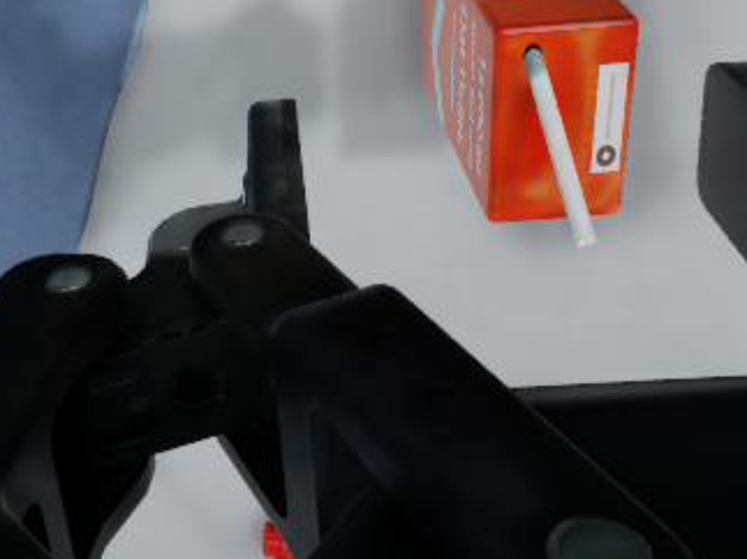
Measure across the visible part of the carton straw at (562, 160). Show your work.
True size ≈ 4.4 cm
Opposite edges: (531, 51), (586, 244)
Apparent size = √((586 − 531)² + (244 − 51)²) = 201 px
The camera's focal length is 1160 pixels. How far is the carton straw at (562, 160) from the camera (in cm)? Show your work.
Depth = focal length × true size ÷ apparent size = 1160 × 4.4 ÷ 201 = 25.4 cm
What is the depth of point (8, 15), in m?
0.331
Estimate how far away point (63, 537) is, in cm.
10.7
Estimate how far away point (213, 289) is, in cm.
11.7
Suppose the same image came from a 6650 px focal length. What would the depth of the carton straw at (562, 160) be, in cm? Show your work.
Depth = focal length × true size ÷ apparent size = 6650 × 4.4 ÷ 201 = 145.6 cm
